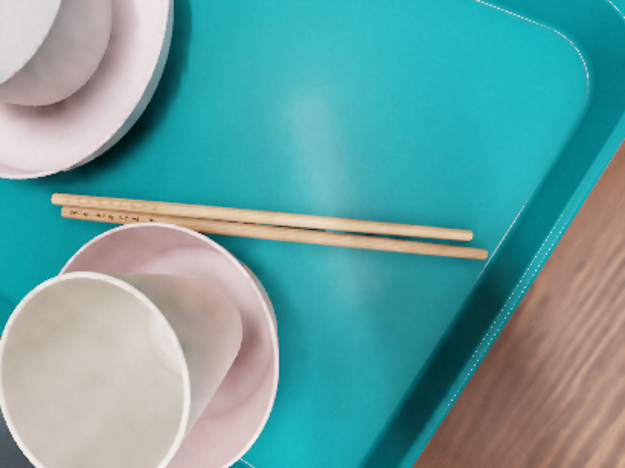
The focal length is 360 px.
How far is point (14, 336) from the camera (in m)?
0.130
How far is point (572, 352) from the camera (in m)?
0.171
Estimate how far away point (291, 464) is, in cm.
19.6
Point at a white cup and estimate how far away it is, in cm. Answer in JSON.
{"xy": [110, 409], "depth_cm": 15.8}
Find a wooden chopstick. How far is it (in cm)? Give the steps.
Pixel: (58, 198)
Opposite edges: (51, 199), (472, 235)
Span in pixels = √((472 - 51)² + (235 - 199)²) = 423 px
Real span ≈ 23.6 cm
Distance = focal length · real span / span in pixels = 360 · 23.6 / 423 = 20.1 cm
